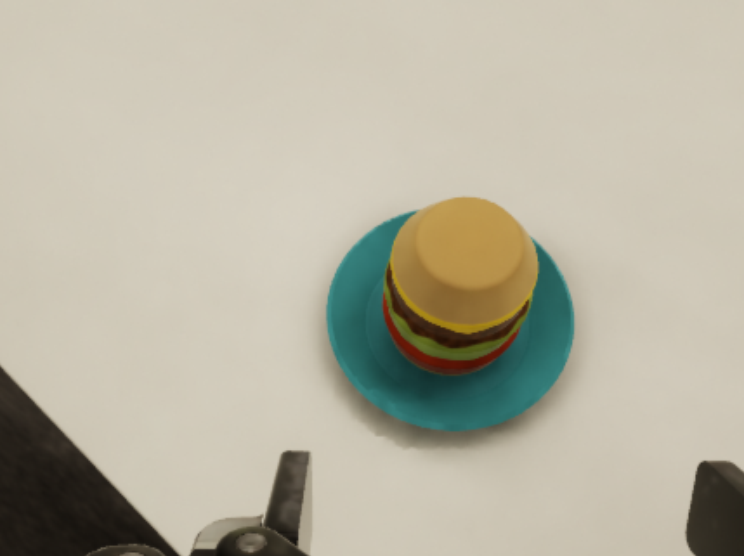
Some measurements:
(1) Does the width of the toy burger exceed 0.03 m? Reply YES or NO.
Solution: YES
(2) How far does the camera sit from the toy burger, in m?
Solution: 0.228
